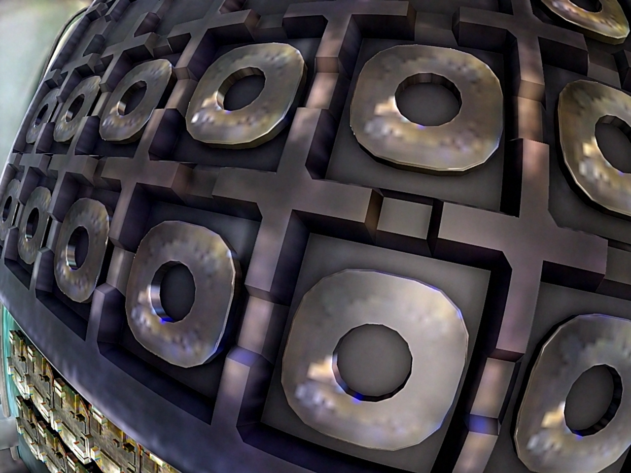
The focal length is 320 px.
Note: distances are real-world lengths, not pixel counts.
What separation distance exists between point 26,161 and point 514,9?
0.279 meters

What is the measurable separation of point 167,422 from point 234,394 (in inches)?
1.15

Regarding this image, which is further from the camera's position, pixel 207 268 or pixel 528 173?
pixel 207 268

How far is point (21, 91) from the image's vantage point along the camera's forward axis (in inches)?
8.28

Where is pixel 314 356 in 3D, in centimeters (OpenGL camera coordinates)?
(0.0, -3.1, -7.9)

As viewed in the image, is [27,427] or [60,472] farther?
[27,427]

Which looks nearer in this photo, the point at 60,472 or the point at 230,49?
the point at 230,49

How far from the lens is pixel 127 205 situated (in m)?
0.105

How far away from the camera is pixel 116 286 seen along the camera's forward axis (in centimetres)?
10.5

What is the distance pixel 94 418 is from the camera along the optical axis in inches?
5.21

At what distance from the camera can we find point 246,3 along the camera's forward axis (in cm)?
12.7

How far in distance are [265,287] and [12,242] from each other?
0.196 metres

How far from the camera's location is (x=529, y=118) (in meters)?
0.075

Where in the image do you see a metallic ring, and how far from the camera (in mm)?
(484,108), 80 mm

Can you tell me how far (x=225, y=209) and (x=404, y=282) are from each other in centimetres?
5.8

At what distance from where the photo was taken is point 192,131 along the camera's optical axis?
10.8 centimetres

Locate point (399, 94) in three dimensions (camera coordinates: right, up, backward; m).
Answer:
(0.026, 0.045, -0.092)

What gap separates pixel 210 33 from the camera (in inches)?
4.65
